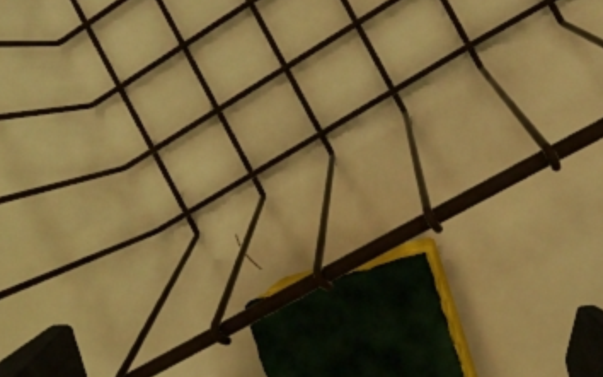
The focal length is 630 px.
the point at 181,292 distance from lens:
262 mm
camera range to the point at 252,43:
244 mm
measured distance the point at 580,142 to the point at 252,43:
140 mm
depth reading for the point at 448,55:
220 mm
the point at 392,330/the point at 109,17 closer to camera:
the point at 392,330
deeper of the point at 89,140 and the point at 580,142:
the point at 89,140
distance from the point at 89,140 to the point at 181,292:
72 mm
